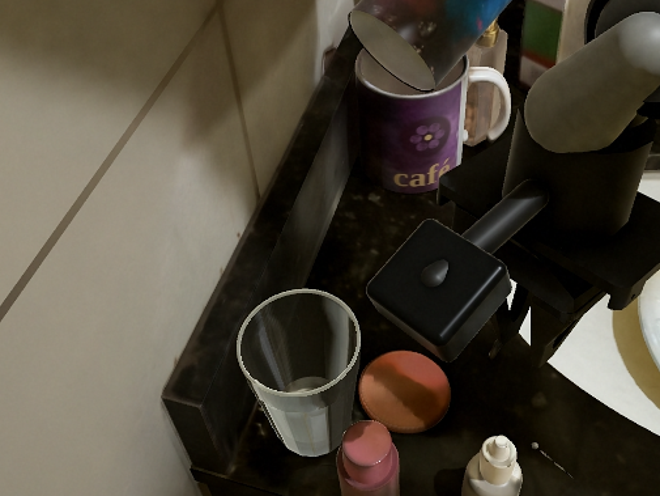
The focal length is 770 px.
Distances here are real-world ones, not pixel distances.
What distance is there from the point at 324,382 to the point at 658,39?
0.302 m

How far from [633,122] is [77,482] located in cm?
28.3

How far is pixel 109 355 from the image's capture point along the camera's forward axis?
1.136 ft

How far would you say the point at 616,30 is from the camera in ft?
0.833

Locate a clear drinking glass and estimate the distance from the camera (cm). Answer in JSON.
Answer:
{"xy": [306, 394], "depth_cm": 38.9}

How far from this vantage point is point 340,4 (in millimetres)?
584

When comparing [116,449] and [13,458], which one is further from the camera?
[116,449]

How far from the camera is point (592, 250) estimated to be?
12.88 inches

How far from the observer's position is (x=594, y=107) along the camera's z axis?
275 mm

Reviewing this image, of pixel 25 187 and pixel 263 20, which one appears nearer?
pixel 25 187

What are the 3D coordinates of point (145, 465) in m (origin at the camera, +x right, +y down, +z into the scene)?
(-0.097, 0.114, 0.406)

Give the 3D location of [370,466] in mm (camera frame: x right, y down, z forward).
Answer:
(20, 106, 376)

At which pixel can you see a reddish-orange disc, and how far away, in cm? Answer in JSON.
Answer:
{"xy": [387, 399], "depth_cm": 47.5}

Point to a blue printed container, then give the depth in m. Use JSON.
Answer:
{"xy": [450, 16], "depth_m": 0.499}

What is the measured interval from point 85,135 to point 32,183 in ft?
0.114

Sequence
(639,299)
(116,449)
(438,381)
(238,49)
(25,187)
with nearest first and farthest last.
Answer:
(25,187) → (116,449) → (238,49) → (438,381) → (639,299)

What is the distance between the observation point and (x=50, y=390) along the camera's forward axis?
30.6cm

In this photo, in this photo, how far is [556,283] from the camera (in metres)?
0.337

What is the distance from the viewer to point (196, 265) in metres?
0.420

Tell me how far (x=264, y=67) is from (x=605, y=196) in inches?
8.93
